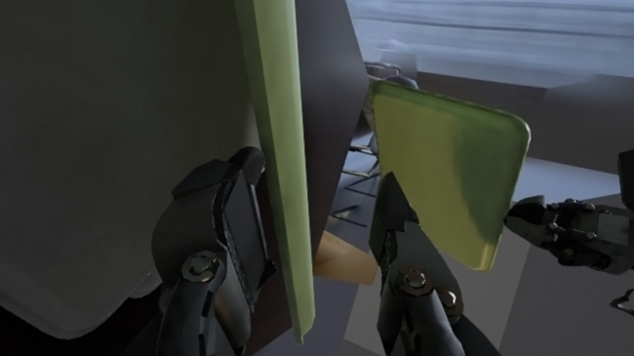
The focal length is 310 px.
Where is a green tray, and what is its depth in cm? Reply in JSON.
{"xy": [441, 138], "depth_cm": 39.0}
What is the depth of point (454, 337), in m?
0.064
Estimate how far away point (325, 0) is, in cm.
42.3
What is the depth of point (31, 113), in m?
0.137
